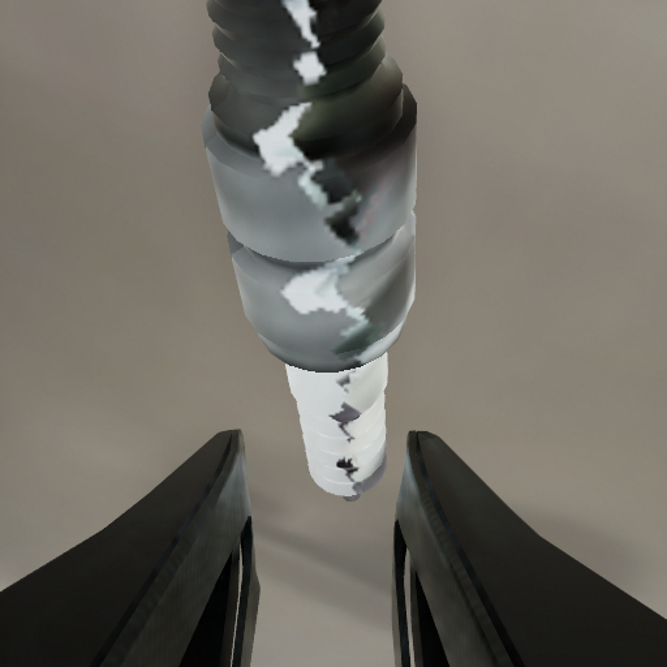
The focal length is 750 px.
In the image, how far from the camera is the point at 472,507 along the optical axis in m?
0.076

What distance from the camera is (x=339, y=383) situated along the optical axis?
0.082m

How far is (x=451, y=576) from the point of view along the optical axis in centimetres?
6.1

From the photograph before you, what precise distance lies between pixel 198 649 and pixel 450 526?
37 mm

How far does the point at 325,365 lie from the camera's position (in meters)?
0.076

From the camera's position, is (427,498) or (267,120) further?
(427,498)

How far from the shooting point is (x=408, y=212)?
0.067 meters

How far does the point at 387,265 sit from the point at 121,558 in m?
0.034

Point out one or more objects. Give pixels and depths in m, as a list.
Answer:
- spark plug (309, 211): 0.060 m

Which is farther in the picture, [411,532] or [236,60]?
[411,532]

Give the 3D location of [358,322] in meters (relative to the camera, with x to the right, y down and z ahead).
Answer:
(0.002, -0.001, 0.071)

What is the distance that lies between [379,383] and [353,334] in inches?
0.63

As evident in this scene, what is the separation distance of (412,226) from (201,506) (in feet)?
0.113

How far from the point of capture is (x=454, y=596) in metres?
0.060

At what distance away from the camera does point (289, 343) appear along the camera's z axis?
73 millimetres

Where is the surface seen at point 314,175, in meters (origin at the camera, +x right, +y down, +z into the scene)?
(-0.001, -0.012, 0.058)

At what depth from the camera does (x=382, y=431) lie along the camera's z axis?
9.8 centimetres
